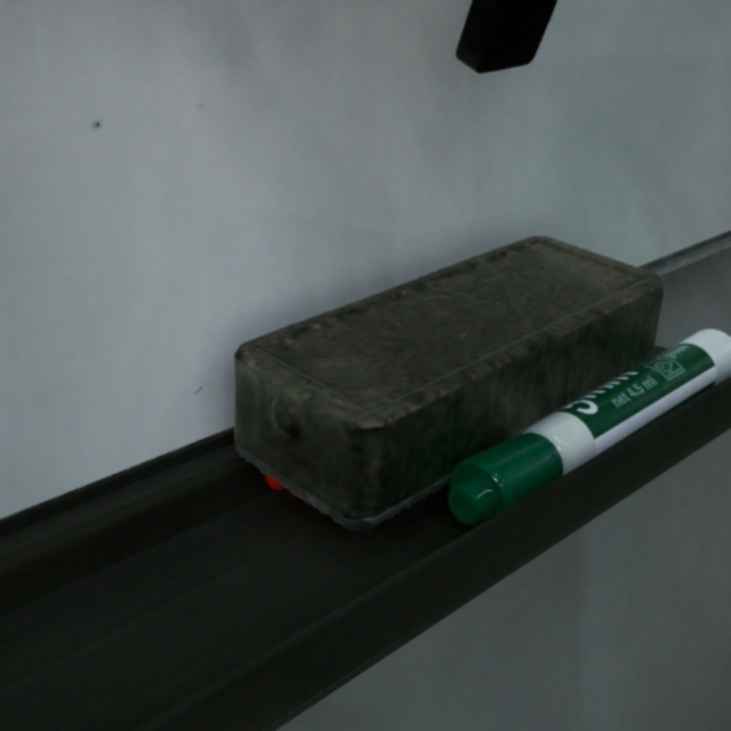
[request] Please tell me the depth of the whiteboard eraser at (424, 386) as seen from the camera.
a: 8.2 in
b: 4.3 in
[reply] a
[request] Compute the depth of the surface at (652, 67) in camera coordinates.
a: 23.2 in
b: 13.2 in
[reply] b
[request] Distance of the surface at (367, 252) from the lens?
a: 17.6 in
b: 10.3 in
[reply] b
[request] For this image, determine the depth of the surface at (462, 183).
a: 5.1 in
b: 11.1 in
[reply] b
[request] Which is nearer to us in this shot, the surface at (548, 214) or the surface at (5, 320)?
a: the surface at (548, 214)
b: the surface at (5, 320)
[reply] b
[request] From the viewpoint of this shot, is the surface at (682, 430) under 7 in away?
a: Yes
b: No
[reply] b
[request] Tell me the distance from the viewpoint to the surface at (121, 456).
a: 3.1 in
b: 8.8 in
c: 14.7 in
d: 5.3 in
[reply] b
